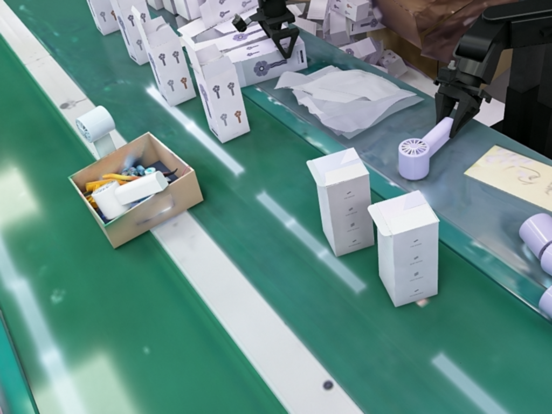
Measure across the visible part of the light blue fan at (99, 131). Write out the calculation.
Actual span ≈ 7.0 cm
Edges: (86, 139), (114, 123)
Span in the image = √((114 − 86)² + (139 − 123)²) = 32 px
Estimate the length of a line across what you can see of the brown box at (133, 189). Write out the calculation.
Actual span ≈ 20.1 cm
Edges: (91, 213), (183, 161)
Span in the image = √((183 − 91)² + (213 − 161)²) = 106 px
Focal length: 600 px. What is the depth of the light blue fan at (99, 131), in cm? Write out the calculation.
Distance = focal length × actual span / span in the image = 600 × 7.0 / 32 = 131.2 cm
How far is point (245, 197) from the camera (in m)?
1.19
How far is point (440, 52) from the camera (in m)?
2.40
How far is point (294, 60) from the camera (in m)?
1.49
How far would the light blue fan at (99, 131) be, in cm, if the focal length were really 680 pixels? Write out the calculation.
Distance = focal length × actual span / span in the image = 680 × 7.0 / 32 = 148.8 cm
